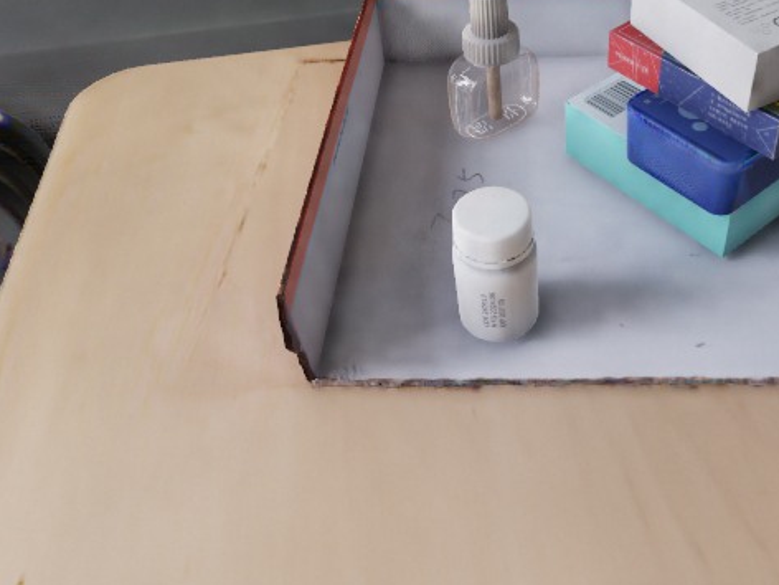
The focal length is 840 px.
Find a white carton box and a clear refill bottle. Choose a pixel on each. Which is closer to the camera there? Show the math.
White carton box: pixel (755, 35), depth ≈ 30.1 cm
Clear refill bottle: pixel (472, 101), depth ≈ 40.8 cm
Comparison: 30.1 < 40.8
Answer: white carton box
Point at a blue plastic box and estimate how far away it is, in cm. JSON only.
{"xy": [657, 133], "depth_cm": 34.1}
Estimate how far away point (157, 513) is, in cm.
29.8
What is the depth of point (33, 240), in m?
0.400
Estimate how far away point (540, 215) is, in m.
0.392
